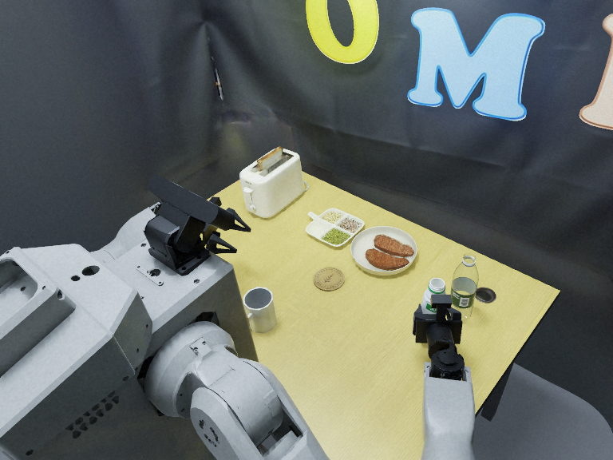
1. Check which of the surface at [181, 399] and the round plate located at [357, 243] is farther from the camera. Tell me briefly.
The more distant is the round plate located at [357, 243].
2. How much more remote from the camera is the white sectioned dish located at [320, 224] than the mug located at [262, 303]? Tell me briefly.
299 mm more distance.
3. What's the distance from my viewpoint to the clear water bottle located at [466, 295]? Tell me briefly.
I'd estimate 1177 mm.
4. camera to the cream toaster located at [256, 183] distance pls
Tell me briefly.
The camera is 1566 mm from the cream toaster located at [256, 183].
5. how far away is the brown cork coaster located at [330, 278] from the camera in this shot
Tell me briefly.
Maybe 1416 mm.
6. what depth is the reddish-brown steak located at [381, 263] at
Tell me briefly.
1425 mm or so.
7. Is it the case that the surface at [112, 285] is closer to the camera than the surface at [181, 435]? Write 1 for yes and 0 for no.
1
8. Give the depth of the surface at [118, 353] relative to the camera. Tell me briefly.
Approximately 569 mm.
